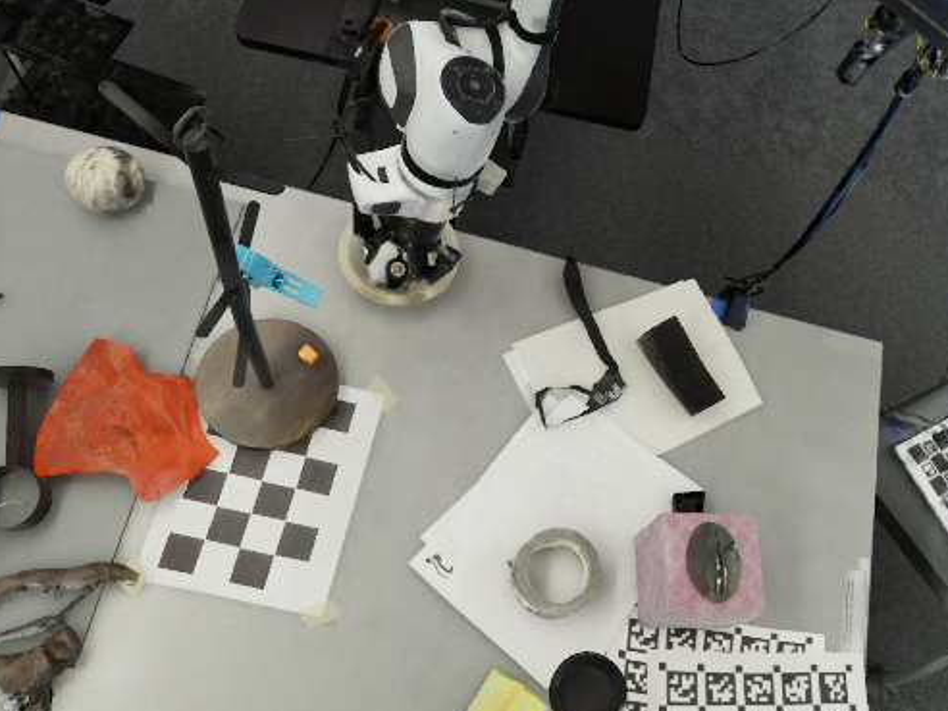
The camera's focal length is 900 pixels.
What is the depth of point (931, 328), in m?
2.241
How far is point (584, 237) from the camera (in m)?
2.159
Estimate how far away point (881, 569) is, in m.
1.977
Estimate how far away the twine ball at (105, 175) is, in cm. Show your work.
Physical size ≈ 8.1 cm
Edges: (105, 146), (105, 211)
Apparent size = 211 − 146 = 65 px
Distance from the camera = focal length × physical size ÷ apparent size = 900 × 8.1 ÷ 65 = 112.2 cm
